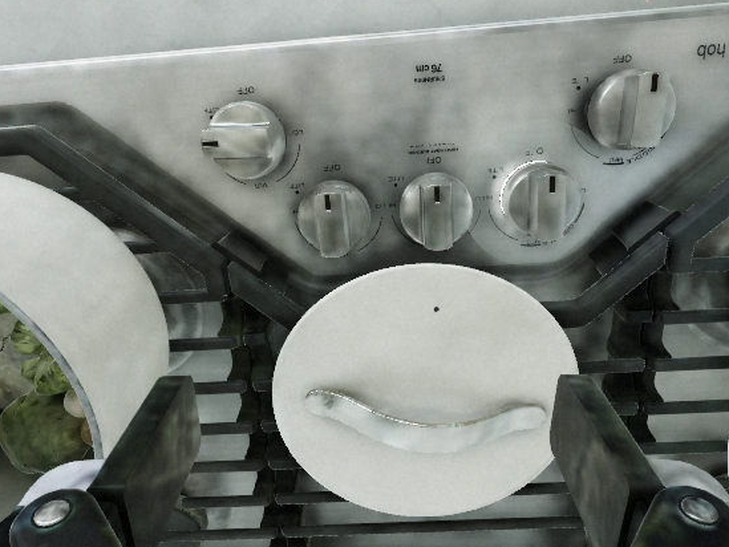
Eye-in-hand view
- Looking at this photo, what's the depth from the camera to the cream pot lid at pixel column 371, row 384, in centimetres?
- ~34.1 centimetres.
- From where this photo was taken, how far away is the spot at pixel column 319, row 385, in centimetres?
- ~34.3 centimetres.
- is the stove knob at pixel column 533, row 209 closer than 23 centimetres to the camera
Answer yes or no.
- No.
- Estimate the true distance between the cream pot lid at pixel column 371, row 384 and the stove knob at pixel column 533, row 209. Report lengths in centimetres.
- ~14.8 centimetres.
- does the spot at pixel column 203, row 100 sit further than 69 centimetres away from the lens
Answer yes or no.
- No.
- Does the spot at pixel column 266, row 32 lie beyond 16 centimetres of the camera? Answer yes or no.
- Yes.
